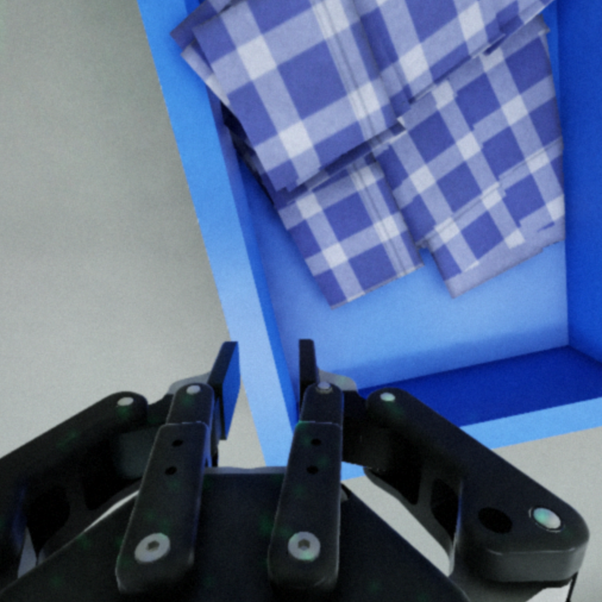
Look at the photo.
The spot at pixel [405, 63] lies at roughly 215 mm from the camera.
The spot at pixel [4, 546] has a depth from the camera of 75 mm.
A straight line from the spot at pixel [88, 218] to the spot at pixel [405, 63] would be 236 mm long.
The vector from the spot at pixel [583, 451] to the spot at pixel [95, 370] has a length of 434 mm.
From the viewpoint of this photo, the spot at pixel [88, 218] is 293 mm away.
Along the camera's viewing axis, the spot at pixel [583, 451] is 365 mm out.
For the spot at pixel [95, 370] versus the spot at pixel [337, 105], closer to the camera is the spot at pixel [337, 105].
